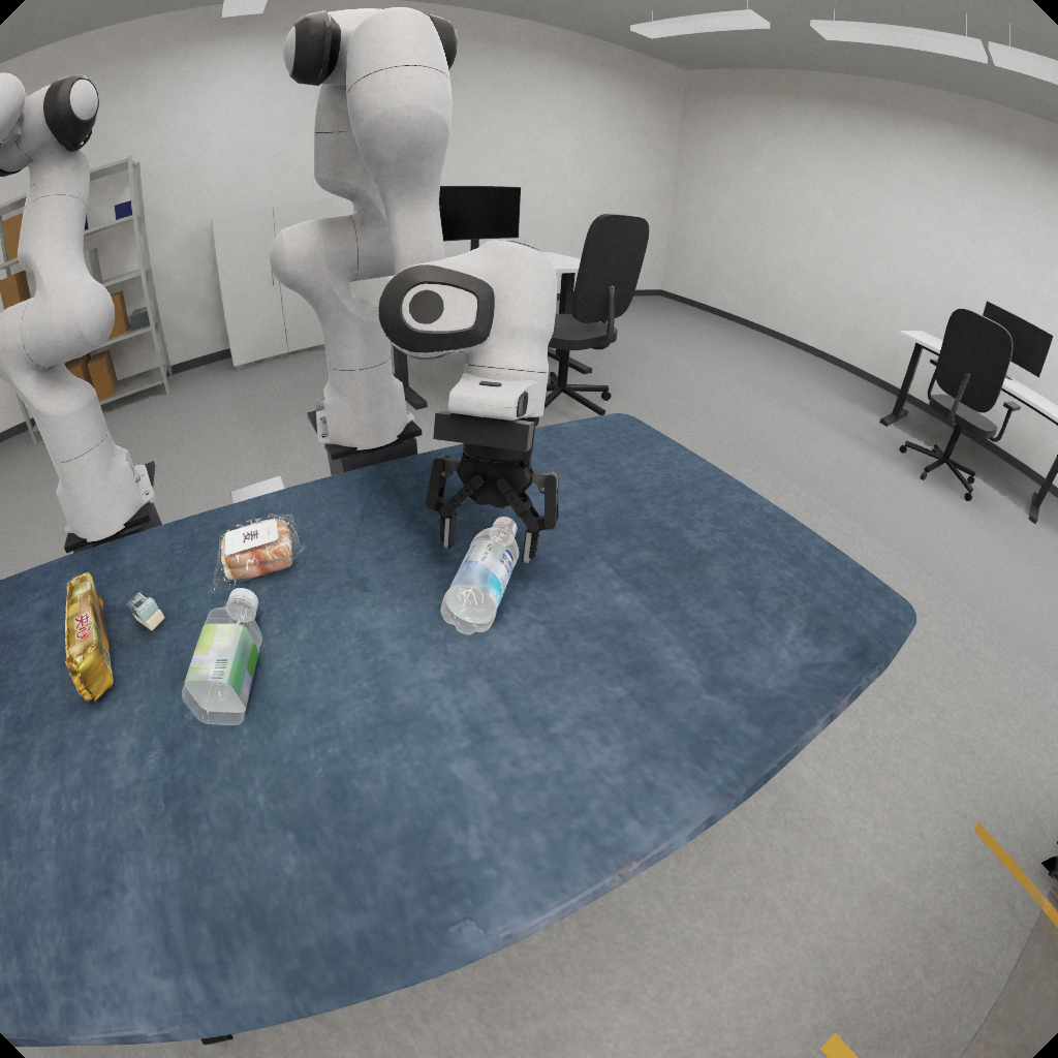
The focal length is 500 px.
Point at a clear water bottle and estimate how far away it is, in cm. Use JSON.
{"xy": [478, 612], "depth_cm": 49.5}
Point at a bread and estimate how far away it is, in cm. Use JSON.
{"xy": [240, 561], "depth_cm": 54.5}
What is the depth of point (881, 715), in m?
1.246
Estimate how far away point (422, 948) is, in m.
0.276
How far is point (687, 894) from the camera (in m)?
0.889
